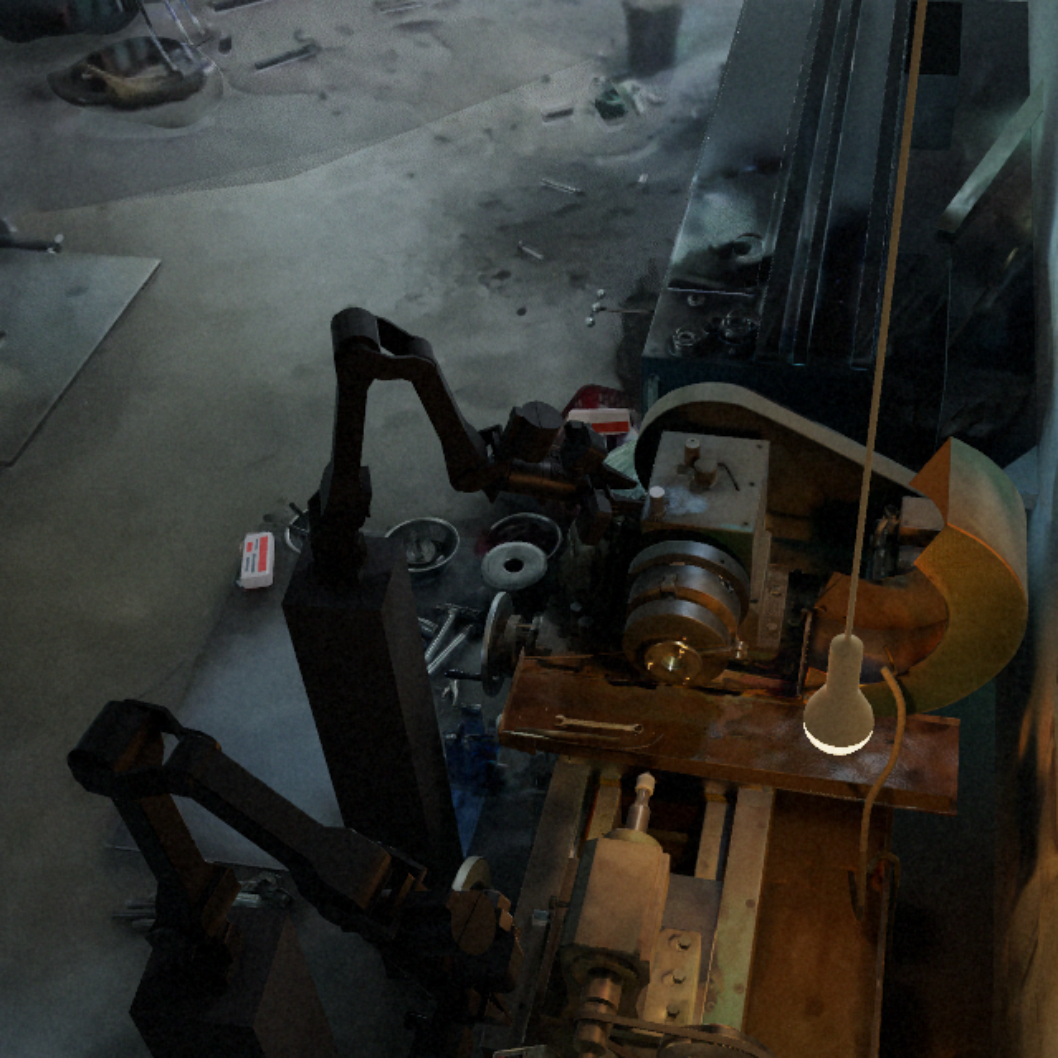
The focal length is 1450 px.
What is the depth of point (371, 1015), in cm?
263.8
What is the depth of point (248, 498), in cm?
370.8
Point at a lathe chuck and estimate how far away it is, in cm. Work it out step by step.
Position in the image: (663, 612)
Edge pixels: (683, 685), (688, 540)
Size in pixels = √((688 − 683)² + (685 − 540)²) = 145 px
Actual size ≈ 20.2 cm
Depth = focal length × actual size / size in pixels = 1450 × 20.2 / 145 = 202.0 cm
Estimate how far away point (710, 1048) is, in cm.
155.4
